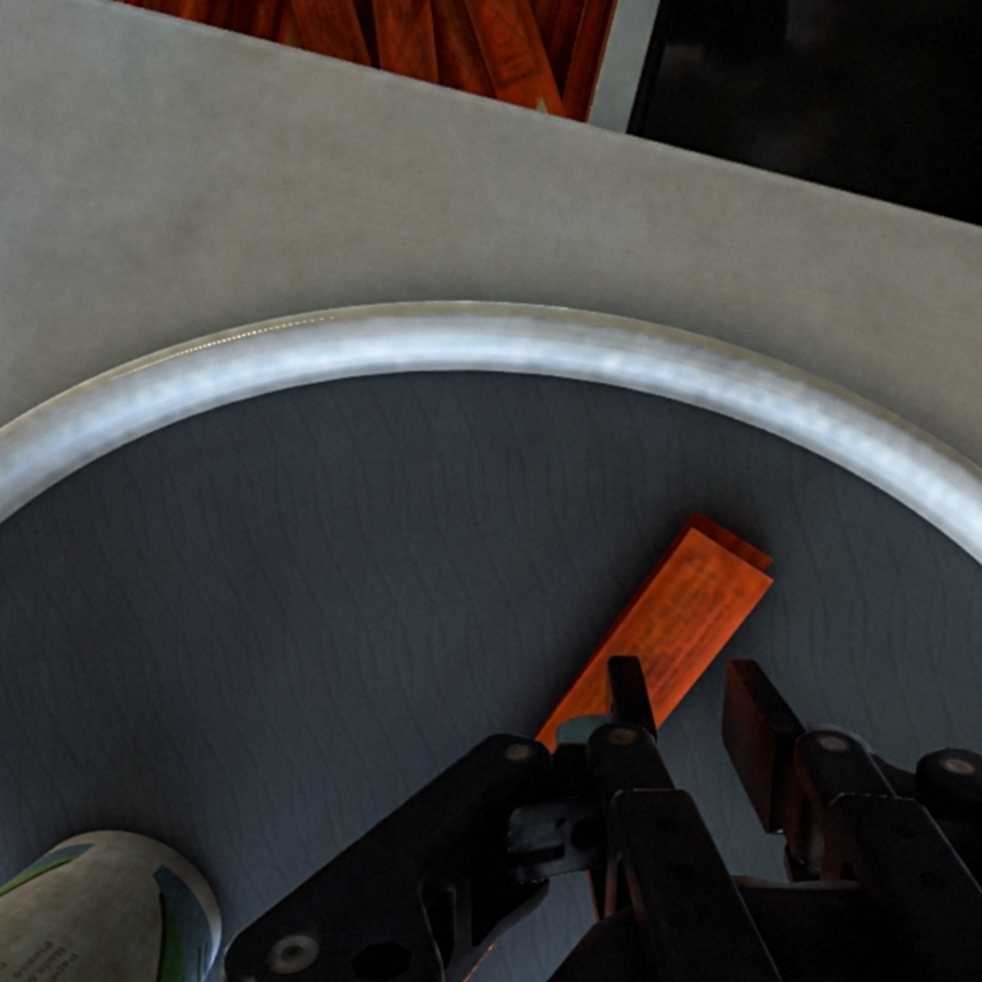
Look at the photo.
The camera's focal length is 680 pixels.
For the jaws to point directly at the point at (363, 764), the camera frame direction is down.
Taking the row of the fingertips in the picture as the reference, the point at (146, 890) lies below it.
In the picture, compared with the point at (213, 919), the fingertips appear higher.
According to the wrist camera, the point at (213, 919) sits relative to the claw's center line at 79 millimetres down.
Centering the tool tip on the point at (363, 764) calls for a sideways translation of 84 millimetres left.
